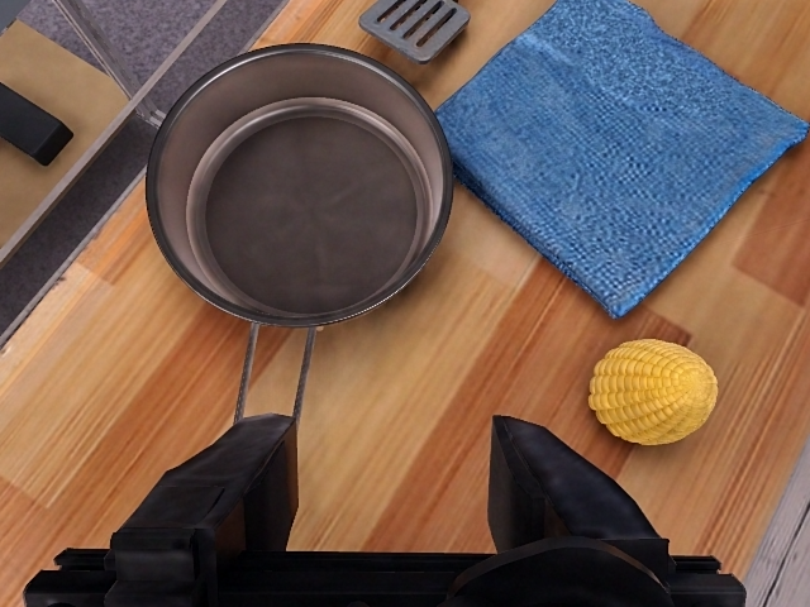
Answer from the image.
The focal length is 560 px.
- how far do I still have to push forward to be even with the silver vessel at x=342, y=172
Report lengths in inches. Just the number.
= 3.9
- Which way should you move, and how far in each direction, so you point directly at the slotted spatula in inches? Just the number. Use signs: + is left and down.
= 0.4, -5.0
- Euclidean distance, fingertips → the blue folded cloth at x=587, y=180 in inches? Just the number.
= 5.2
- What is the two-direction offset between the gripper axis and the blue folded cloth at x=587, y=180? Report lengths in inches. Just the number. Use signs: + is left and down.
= -2.7, -2.5
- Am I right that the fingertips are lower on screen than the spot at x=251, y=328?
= yes
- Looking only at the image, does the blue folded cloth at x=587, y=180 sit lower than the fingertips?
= no
